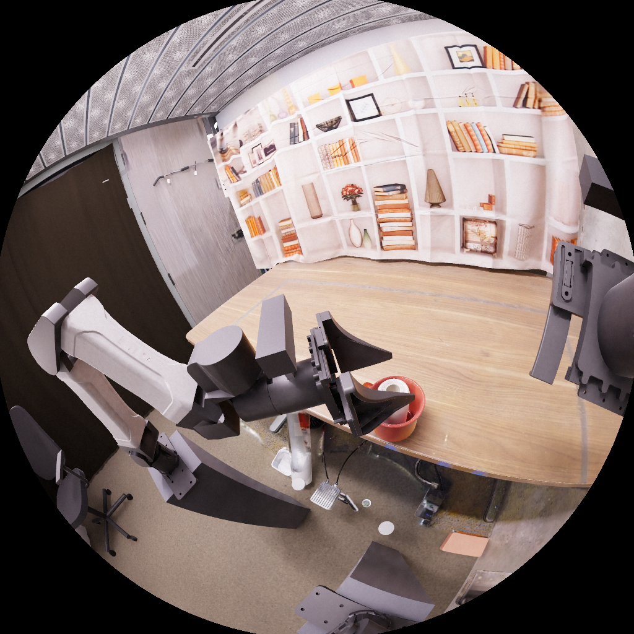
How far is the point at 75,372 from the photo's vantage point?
15.9 cm

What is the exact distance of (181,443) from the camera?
401mm

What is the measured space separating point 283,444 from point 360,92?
176.5 cm

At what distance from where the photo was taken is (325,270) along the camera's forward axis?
94.2cm

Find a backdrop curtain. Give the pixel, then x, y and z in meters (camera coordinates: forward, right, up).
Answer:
(416, 133), at (0.492, 0.320, 0.591)

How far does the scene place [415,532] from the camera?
2.011 ft

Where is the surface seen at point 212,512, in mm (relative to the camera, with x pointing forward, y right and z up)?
(373, -272, -508)

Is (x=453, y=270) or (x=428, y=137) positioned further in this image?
(x=453, y=270)

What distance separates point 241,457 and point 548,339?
1.538 m

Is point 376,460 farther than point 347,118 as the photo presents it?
Yes

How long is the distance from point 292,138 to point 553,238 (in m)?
1.083

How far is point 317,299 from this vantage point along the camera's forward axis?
0.764 m

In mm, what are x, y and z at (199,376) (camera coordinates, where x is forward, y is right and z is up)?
(200, -120, -60)

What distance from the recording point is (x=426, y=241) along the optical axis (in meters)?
0.713

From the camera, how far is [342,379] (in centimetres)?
18.3

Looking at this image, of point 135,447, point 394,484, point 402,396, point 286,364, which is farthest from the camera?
point 394,484

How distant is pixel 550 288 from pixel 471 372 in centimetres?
54.0

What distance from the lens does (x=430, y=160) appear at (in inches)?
21.13
